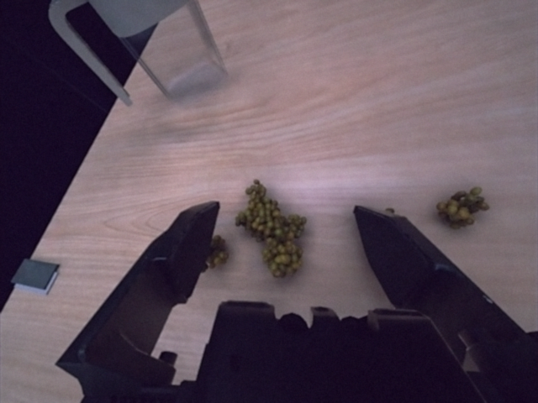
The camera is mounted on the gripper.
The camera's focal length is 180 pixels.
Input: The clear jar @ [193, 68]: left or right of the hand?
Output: left
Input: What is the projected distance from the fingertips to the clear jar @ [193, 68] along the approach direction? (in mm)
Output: 114
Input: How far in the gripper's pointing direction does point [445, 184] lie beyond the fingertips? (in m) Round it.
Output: 0.01
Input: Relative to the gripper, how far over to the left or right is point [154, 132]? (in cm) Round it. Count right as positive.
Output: -14
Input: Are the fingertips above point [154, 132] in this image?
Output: no
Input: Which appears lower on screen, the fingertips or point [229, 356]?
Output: point [229, 356]
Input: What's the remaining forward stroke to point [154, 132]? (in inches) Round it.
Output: 4
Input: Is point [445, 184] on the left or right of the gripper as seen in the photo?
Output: right
